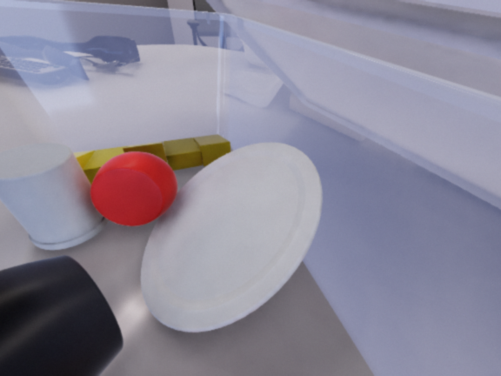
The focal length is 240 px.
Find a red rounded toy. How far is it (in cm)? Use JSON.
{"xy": [126, 181], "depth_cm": 13.6}
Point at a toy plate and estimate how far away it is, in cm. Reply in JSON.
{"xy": [223, 252], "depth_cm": 11.5}
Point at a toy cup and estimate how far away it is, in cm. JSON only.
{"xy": [30, 186], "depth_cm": 11.6}
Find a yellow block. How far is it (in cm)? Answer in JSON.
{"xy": [180, 158], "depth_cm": 20.7}
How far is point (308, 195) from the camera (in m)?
0.113
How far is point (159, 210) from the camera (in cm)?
14.7
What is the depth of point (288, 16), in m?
0.143
